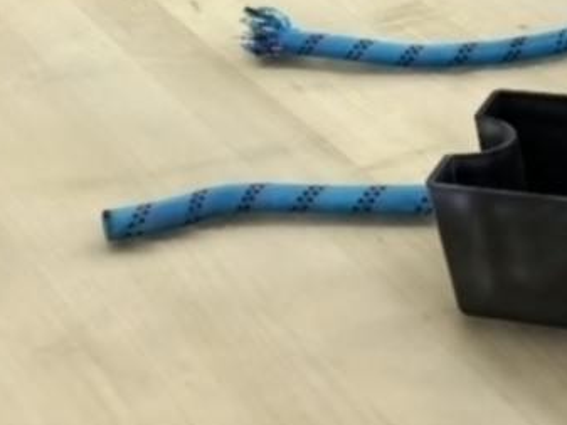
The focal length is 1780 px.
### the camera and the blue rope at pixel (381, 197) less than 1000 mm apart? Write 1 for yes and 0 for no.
1

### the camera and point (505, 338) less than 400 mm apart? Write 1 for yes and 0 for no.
0

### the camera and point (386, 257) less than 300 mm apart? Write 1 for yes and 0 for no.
0

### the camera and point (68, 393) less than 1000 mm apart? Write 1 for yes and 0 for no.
1

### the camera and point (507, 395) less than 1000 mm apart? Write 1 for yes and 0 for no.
1

